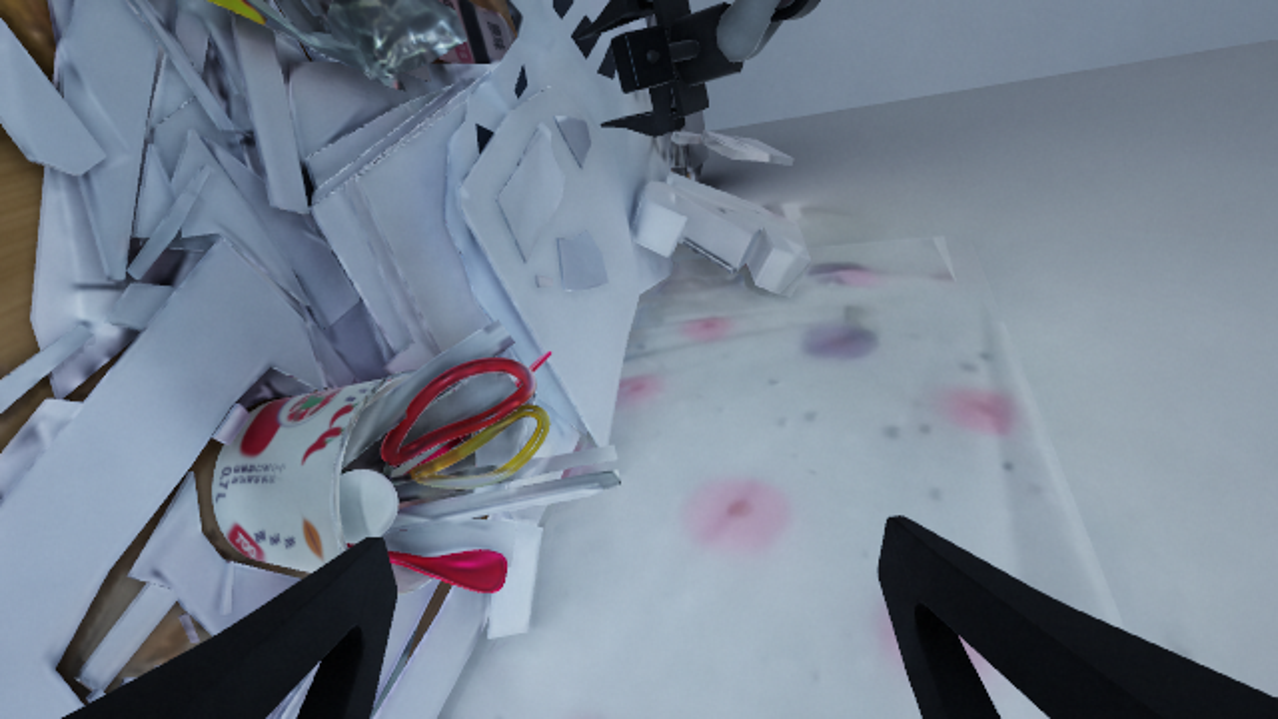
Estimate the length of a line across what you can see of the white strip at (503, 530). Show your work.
Real span: about 4.6 cm
Endpoints: (497, 491), (510, 566)
Span in pixels = sqrt((510 - 497)^2 + (566 - 491)^2) = 76 px
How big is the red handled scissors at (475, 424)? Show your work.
Real span: about 9.3 cm
Endpoints: (381, 455), (533, 405)
Span in pixels = sqrt((533 - 381)^2 + (455 - 405)^2) = 160 px
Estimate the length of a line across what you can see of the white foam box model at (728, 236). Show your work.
Real span: about 26.0 cm
Endpoints: (639, 203), (808, 267)
Span in pixels = sqrt((808 - 639)^2 + (267 - 203)^2) = 181 px
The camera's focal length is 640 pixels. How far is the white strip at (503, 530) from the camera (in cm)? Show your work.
Depth = focal length * real span / span in pixels = 640 * 4.6 / 76 = 38.7 cm
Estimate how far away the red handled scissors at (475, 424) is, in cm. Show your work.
Depth = focal length * real span / span in pixels = 640 * 9.3 / 160 = 37.2 cm
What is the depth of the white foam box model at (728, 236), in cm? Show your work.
Depth = focal length * real span / span in pixels = 640 * 26.0 / 181 = 91.9 cm
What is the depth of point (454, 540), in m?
0.378
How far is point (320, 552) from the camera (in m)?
0.316
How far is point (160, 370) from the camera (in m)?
0.304
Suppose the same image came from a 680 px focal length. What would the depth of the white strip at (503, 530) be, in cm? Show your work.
Depth = focal length * real span / span in pixels = 680 * 4.6 / 76 = 41.2 cm
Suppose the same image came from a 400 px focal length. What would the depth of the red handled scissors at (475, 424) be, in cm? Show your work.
Depth = focal length * real span / span in pixels = 400 * 9.3 / 160 = 23.3 cm
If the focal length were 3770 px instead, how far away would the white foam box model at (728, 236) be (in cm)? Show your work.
Depth = focal length * real span / span in pixels = 3770 * 26.0 / 181 = 541.5 cm
